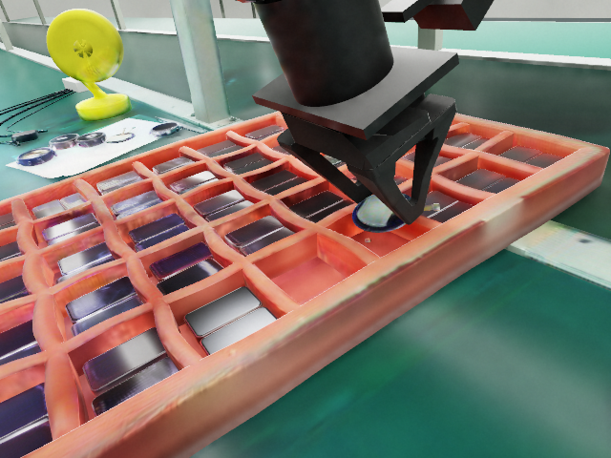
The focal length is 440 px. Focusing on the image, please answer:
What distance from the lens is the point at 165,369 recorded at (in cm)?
22.8

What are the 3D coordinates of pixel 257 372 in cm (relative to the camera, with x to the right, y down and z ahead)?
(-2.4, 7.1, 21.6)

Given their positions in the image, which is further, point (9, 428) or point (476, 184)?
point (476, 184)

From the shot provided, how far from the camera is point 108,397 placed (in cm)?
21.7

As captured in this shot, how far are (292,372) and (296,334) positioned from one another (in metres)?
0.02

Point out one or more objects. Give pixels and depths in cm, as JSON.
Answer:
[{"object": "white metal post", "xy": [201, 61], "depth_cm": 62.3}, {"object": "orange tray", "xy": [316, 283], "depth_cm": 28.9}]

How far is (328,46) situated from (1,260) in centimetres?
31.3

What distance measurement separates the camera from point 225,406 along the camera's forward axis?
21.3cm

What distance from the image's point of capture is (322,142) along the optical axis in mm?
240

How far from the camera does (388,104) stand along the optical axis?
20.0 cm

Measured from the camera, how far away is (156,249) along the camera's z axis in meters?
0.31

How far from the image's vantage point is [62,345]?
0.785 ft

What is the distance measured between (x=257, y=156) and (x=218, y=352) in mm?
284

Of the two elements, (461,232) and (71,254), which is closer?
(461,232)

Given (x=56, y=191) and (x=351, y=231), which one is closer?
(x=351, y=231)

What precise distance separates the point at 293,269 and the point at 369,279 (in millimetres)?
72

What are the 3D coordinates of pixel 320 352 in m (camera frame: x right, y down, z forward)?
(0.008, 0.068, 0.239)

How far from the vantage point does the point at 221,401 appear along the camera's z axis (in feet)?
0.69
